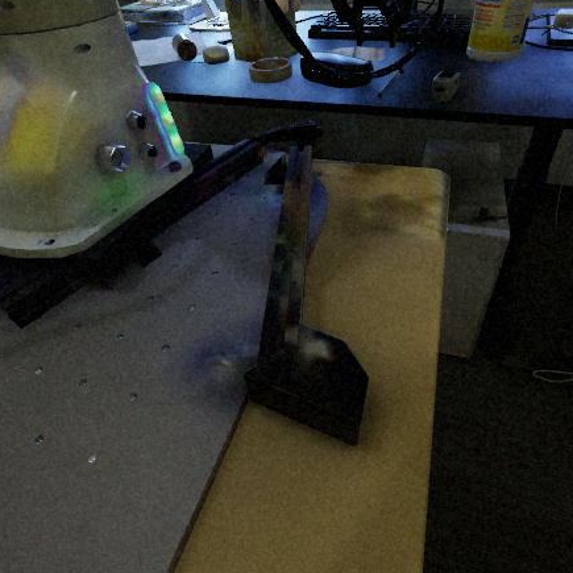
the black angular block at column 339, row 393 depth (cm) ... 23.4
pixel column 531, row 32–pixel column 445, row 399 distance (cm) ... 94.5
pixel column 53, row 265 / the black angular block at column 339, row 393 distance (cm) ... 26.2
